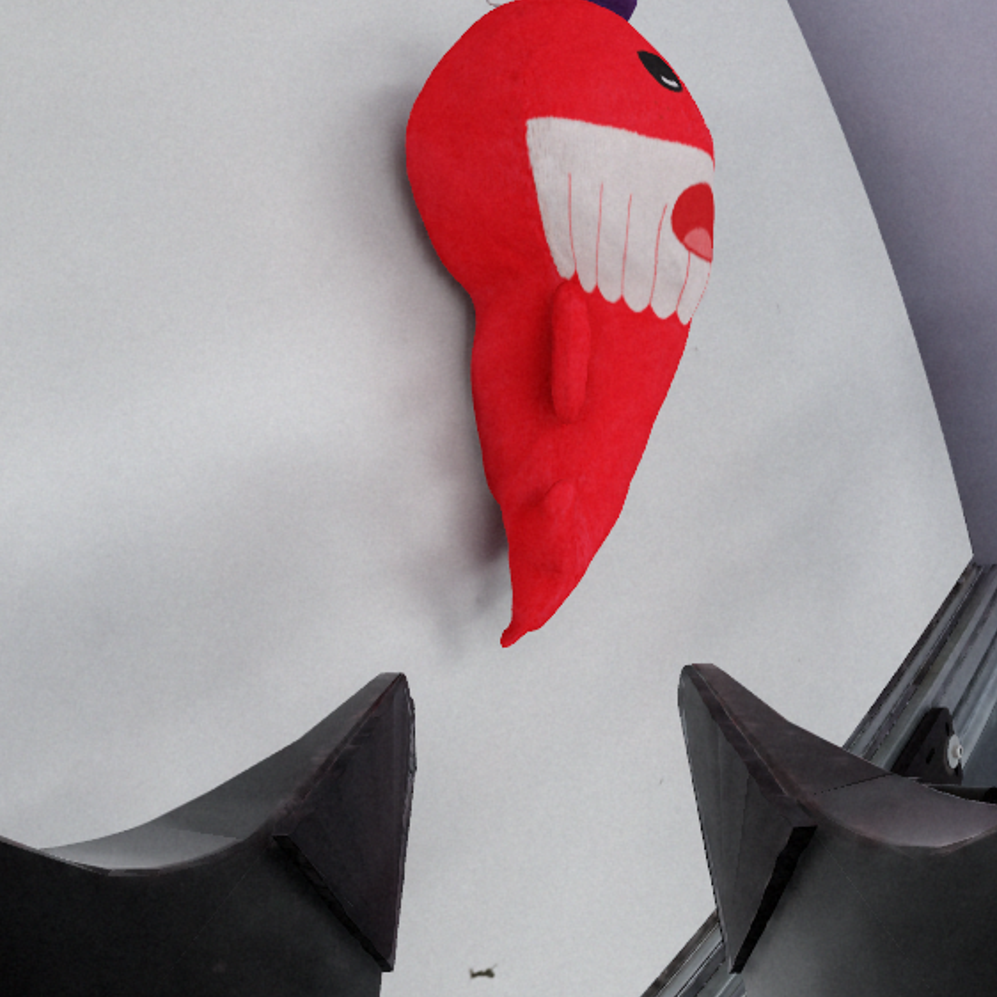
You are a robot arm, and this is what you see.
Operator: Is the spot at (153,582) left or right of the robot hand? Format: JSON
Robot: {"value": "left"}
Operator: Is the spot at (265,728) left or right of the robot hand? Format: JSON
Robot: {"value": "left"}
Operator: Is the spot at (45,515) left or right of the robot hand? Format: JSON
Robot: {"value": "left"}
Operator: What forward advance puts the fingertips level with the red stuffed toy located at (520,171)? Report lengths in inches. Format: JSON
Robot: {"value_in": 6.4}
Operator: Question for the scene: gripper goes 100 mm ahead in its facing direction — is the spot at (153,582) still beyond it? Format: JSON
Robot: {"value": false}
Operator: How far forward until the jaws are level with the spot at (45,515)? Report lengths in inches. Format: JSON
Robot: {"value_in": 2.6}
